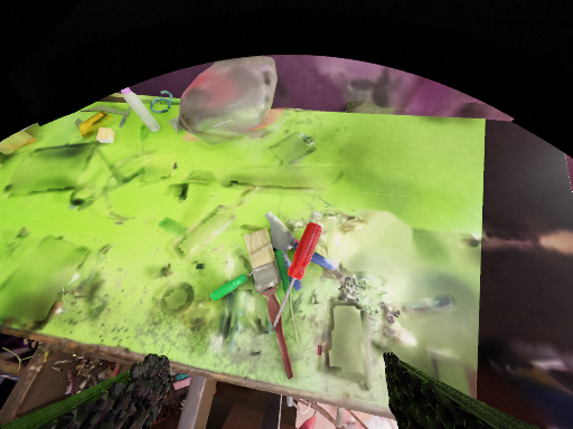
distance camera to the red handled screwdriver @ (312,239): 34 cm
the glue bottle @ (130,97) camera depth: 46 cm
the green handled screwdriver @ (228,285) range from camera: 35 cm
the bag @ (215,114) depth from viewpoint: 46 cm
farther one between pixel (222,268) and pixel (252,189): pixel (252,189)
